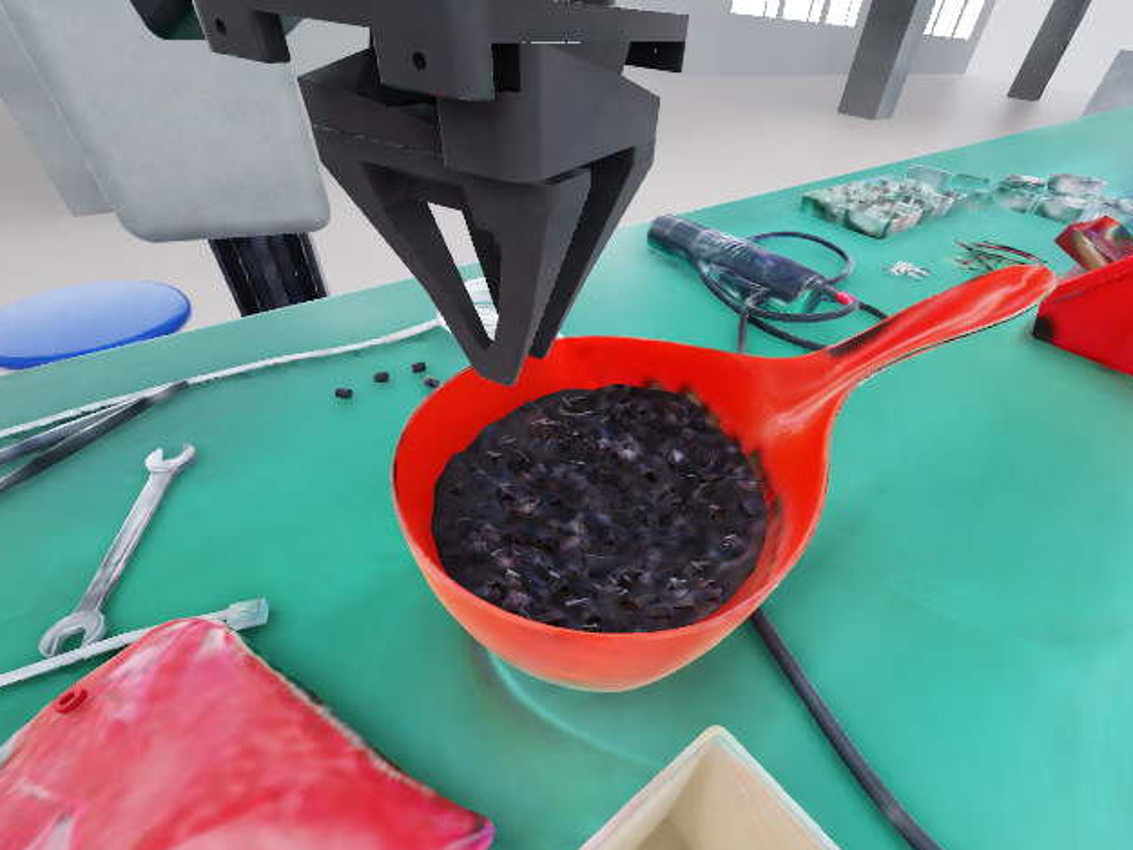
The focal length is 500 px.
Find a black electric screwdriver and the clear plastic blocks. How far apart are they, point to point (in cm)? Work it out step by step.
Black electric screwdriver: pixel (720, 249), depth ≈ 50.3 cm
Clear plastic blocks: pixel (1077, 207), depth ≈ 82.5 cm
Offset in the image plane ≈ 68.2 cm
Depth offset = 82.5 - 50.3 = 32.2 cm
Total distance = √(offset in the image plane² + depth offset²) = √(68.2² + 32.2²) = 75.4 cm
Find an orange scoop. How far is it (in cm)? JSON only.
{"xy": [811, 390], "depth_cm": 22.7}
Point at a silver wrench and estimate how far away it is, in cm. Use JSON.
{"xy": [160, 472], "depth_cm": 27.0}
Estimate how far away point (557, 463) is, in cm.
23.4
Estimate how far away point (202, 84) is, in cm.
40.4
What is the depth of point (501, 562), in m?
0.187
